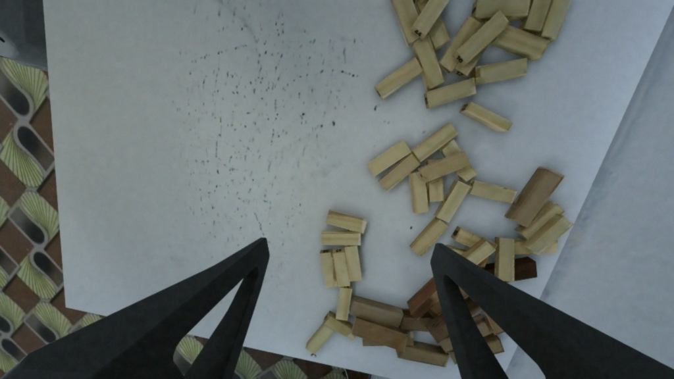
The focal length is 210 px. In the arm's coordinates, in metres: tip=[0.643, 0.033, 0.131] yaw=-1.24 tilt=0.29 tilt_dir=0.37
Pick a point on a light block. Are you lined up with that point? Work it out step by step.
Light block: pixel (387, 86)
Where the gripper would land: (349, 188)
Error right in the picture: about 0.037 m
Error up in the picture: about 0.118 m
Picture right, in the arm's axes = (cos(yaw), sin(yaw)) = (cos(-1.24), sin(-1.24)) = (0.325, -0.946)
Picture up, in the arm's axes = (-sin(yaw), cos(yaw)) = (0.946, 0.325)
Move = error right * picture right + error up * picture up = 0.037 * (0.325, -0.946) + 0.118 * (0.946, 0.325) = (0.124, 0.003) m
Goal = tip + move = (0.643, 0.033) + (0.124, 0.003) = (0.767, 0.036) m
Length of the move = sqrt(0.124^2 + 0.003^2) = 0.124 m
Lined up (within 0.02 m)? 0.124 >= 0.02, so no
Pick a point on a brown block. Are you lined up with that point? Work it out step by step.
Brown block: pixel (393, 336)
Where the gripper would land: (349, 188)
Error right in the picture: about 0.067 m
Error up in the picture: about -0.191 m
Picture right, in the arm's axes = (cos(yaw), sin(yaw)) = (cos(-1.24), sin(-1.24)) = (0.325, -0.946)
Picture up, in the arm's axes = (-sin(yaw), cos(yaw)) = (0.946, 0.325)
Move = error right * picture right + error up * picture up = 0.067 * (0.325, -0.946) + (-0.191) * (0.946, 0.325) = (-0.159, -0.125) m
Goal = tip + move = (0.643, 0.033) + (-0.159, -0.125) = (0.484, -0.092) m
Length of the move = sqrt((-0.159)^2 + (-0.125)^2) = 0.202 m
Lined up (within 0.02 m)? 0.202 >= 0.02, so no
